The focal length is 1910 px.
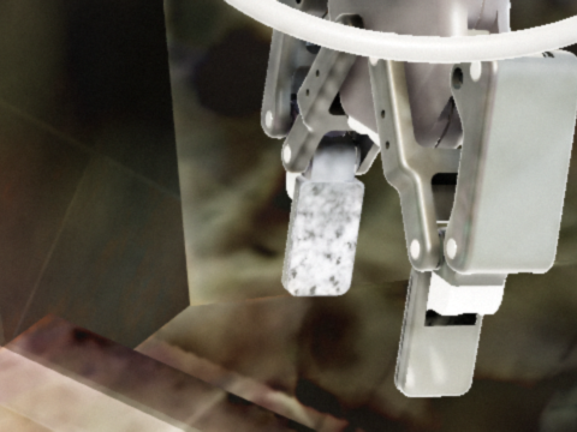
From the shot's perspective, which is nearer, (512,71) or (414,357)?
(512,71)

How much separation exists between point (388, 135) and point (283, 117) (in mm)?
89

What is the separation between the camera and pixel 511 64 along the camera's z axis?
1.585ft

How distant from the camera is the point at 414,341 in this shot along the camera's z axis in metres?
0.527

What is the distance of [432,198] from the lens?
517 millimetres

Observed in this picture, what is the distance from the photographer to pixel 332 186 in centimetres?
59.9

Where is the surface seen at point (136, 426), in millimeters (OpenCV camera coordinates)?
(-154, 214, 1937)

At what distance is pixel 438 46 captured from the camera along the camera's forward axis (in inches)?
14.66

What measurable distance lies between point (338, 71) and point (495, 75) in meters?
0.087

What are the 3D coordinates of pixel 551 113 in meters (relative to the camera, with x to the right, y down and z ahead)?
(0.067, -0.026, 0.490)

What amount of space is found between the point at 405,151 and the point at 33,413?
1.489 metres

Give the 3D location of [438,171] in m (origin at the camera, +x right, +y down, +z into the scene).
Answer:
(0.041, -0.012, 0.520)

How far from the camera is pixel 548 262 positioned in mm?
503

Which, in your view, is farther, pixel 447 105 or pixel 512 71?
pixel 447 105

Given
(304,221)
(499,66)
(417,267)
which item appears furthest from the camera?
(304,221)

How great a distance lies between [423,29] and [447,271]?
6.6 cm

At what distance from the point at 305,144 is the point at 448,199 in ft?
0.231

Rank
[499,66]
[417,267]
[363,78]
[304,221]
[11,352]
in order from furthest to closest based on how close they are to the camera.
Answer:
[11,352] > [304,221] > [363,78] > [417,267] > [499,66]

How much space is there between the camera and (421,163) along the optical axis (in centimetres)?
51.9

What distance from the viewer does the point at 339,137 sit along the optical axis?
0.602 m

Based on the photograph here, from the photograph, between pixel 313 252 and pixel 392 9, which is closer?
pixel 392 9

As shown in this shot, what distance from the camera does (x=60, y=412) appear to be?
6.434ft
